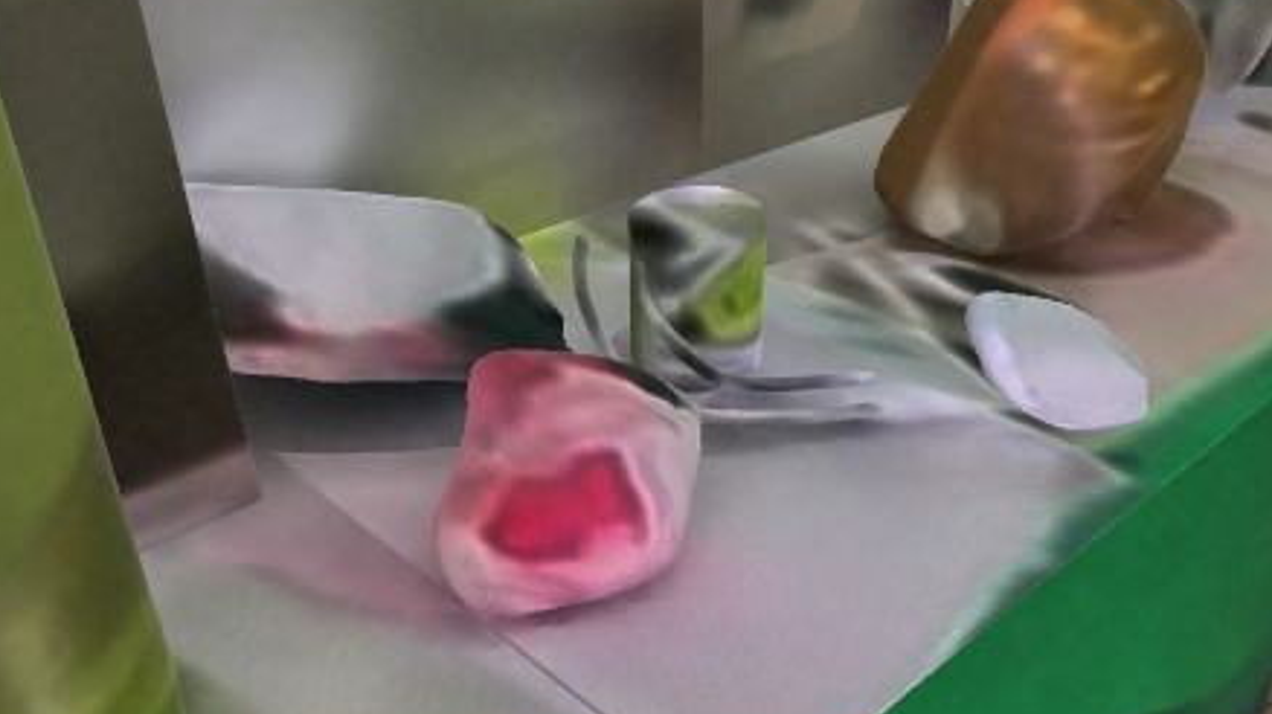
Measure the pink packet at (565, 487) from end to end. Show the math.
Actual size ≈ 6.4 cm
Edges: (453, 465), (687, 512)
Size in the image = √((687 - 453)² + (512 - 465)²) = 239 px
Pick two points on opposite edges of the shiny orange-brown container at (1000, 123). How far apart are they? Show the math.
Actual size ≈ 10.2 cm
Edges: (947, 46), (1164, 178)
Size in the image = √((1164 - 947)² + (178 - 46)²) = 254 px
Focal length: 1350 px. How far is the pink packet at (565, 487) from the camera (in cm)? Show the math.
Distance = focal length × actual size / size in the image = 1350 × 6.4 / 239 = 36.2 cm
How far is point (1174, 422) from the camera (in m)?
0.425
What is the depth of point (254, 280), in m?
0.399
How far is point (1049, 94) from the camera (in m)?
0.492
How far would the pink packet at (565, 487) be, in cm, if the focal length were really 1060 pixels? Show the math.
Distance = focal length × actual size / size in the image = 1060 × 6.4 / 239 = 28.4 cm
